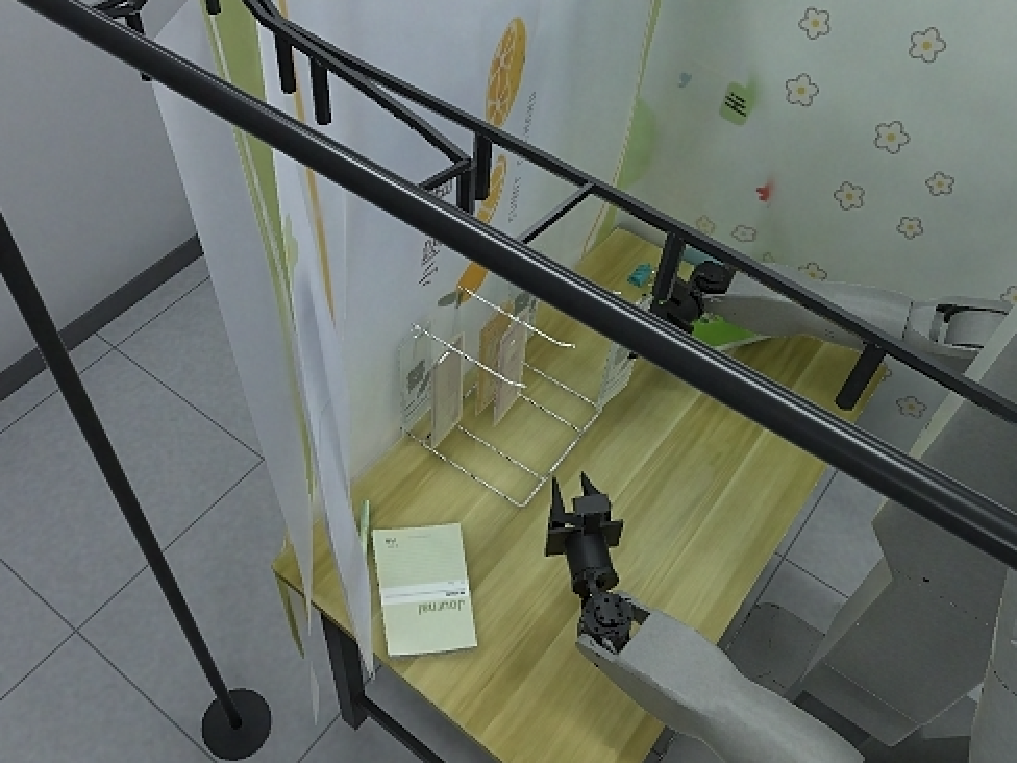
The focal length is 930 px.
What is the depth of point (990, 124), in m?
1.361
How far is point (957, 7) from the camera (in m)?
1.290
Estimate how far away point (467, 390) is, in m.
1.666
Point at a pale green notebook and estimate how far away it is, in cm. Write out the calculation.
Location: (407, 576)
Edges: (415, 527), (433, 656)
Apparent size = sqrt((433 - 415)**2 + (656 - 527)**2) = 130 px
Real size ~ 20.6 cm
Depth = focal length * real size / apparent size = 930 * 20.6 / 130 = 147.4 cm
